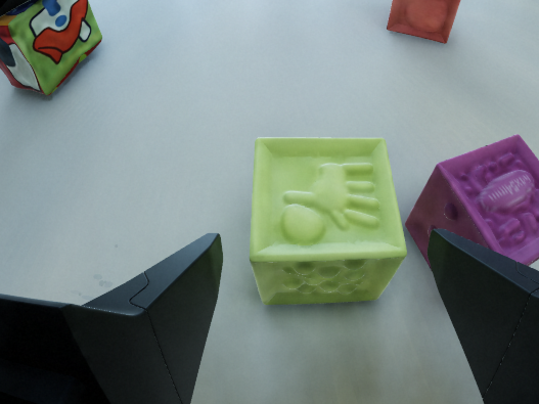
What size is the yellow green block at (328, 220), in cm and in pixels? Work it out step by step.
Actual size: about 5.2 cm
Edges: (250, 220), (400, 220)
Size in pixels = 400 - 250 = 150 px
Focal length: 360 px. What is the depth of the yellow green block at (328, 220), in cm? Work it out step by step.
Distance = focal length * actual size / size in pixels = 360 * 5.2 / 150 = 12.5 cm
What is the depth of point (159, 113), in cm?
21.9
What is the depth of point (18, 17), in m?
0.17
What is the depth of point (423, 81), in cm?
24.4
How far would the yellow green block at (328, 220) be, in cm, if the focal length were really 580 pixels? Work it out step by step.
Distance = focal length * actual size / size in pixels = 580 * 5.2 / 150 = 20.1 cm
